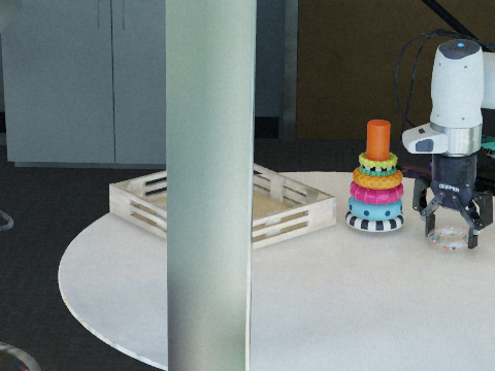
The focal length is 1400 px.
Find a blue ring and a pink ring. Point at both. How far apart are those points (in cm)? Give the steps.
Blue ring: pixel (370, 212), depth ~ 245.5 cm
Pink ring: pixel (382, 197), depth ~ 244.9 cm
Difference in the image plane ~ 3.4 cm
Depth difference = 245.5 - 244.9 = 0.6 cm
Distance = sqrt(difference in the image plane**2 + depth difference**2) = sqrt(3.4**2 + 0.6**2) = 3.5 cm
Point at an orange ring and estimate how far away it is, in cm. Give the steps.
Position in the image: (371, 183)
Opposite edges: (352, 177), (402, 180)
Size in pixels = sqrt((402 - 352)**2 + (180 - 177)**2) = 50 px
Actual size ~ 8.7 cm
Depth = focal length * actual size / size in pixels = 1400 * 8.7 / 50 = 243.6 cm
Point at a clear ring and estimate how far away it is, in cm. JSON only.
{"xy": [458, 244], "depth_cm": 238.7}
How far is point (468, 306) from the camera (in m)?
2.196
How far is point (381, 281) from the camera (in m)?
2.278
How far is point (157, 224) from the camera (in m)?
2.446
